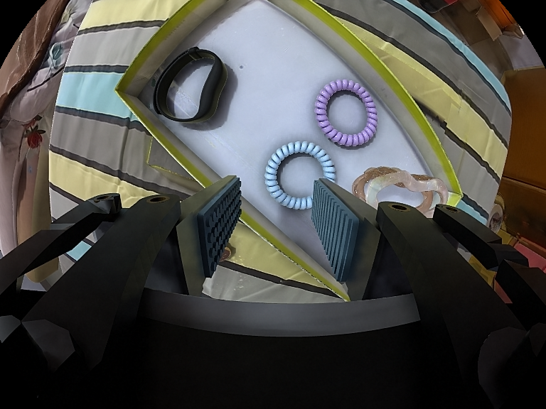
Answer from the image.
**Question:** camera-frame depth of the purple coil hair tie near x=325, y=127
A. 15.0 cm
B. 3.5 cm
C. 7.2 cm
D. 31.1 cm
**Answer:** A

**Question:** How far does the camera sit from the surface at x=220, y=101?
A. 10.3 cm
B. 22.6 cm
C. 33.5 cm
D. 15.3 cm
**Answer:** D

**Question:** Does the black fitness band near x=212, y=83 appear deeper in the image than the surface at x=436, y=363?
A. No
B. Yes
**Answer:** B

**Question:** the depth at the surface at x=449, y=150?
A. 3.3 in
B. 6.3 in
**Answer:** B

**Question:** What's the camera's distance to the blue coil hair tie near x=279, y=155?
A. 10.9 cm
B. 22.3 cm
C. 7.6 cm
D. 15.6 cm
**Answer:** D

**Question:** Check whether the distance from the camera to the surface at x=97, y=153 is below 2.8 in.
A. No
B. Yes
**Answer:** A

